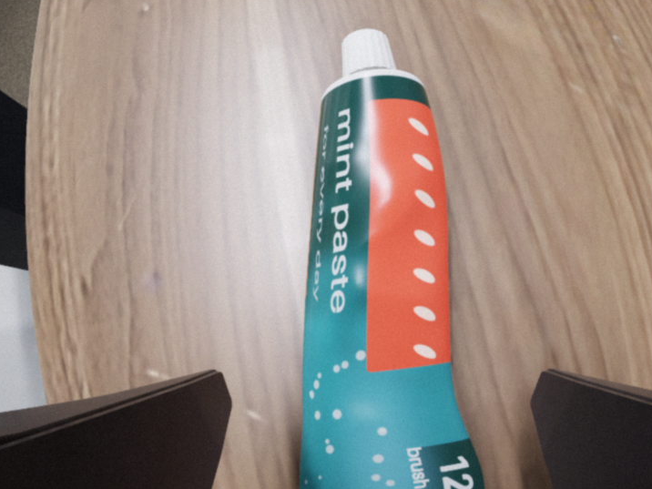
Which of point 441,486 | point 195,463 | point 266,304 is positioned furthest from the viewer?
point 266,304

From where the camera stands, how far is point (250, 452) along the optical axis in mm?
143

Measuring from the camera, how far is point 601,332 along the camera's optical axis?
0.14 meters

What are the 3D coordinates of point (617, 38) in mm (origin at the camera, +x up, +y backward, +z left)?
(88, -158, -116)

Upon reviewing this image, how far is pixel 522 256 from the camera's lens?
146 mm

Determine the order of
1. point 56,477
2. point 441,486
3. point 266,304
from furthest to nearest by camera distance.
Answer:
point 266,304 > point 441,486 > point 56,477

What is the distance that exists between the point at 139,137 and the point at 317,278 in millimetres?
90

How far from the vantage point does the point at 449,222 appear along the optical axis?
15.1cm

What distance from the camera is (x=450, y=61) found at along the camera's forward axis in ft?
0.53

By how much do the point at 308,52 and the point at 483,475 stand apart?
15.6cm

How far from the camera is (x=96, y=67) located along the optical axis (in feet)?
0.58

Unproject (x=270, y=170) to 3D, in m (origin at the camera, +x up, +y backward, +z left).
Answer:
(0.025, -0.159, 0.019)

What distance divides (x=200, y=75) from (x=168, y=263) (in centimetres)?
7.1

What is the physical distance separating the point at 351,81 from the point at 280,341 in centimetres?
8.2

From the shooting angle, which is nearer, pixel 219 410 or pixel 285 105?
pixel 219 410

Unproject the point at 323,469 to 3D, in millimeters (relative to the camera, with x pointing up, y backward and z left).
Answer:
(-66, -130, 2)

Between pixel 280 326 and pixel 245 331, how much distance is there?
0.039 ft

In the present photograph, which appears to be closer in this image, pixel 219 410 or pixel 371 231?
pixel 219 410

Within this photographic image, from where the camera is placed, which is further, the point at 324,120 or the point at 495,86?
the point at 495,86

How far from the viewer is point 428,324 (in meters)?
0.13

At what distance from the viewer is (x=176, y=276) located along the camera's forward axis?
156mm

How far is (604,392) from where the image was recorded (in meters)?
0.06

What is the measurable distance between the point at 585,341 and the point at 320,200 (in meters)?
0.10
